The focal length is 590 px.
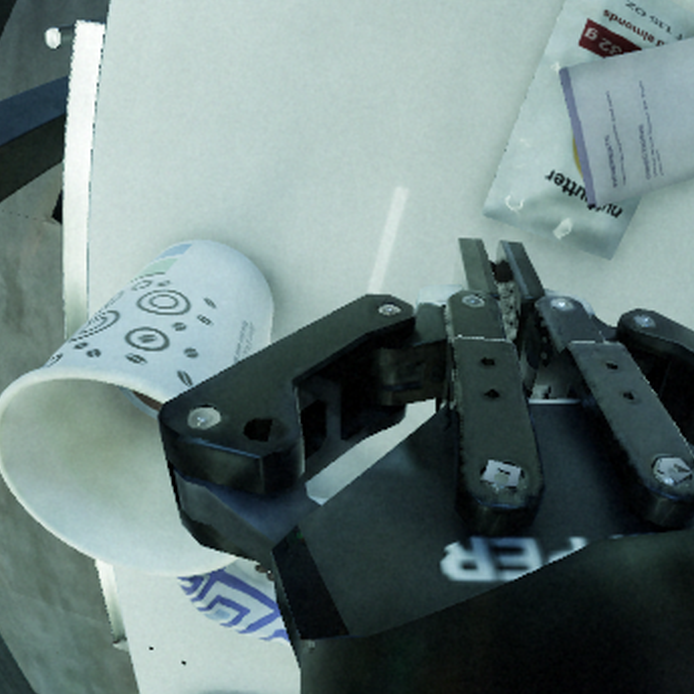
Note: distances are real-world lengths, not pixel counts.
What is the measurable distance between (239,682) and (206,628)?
4.16 inches

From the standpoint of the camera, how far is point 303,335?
0.364 ft

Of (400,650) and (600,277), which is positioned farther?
(600,277)

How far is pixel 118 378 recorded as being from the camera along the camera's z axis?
142mm

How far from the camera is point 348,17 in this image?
0.625 feet

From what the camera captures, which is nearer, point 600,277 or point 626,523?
point 626,523

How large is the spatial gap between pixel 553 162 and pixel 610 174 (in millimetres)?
24

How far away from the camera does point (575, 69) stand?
0.18m

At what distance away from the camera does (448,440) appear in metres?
0.09

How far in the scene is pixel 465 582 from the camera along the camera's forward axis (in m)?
0.07

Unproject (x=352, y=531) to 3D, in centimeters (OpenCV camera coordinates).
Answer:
(0.0, 2.4, 7.6)

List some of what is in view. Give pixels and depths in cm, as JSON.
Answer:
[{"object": "packets", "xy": [531, 190], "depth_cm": 21.5}]

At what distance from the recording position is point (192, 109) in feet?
0.70

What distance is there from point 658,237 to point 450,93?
0.363ft

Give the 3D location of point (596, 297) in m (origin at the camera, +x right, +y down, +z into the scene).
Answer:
(0.110, -0.021, 0.247)

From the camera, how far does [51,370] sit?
14.3cm

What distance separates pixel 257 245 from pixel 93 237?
0.252ft
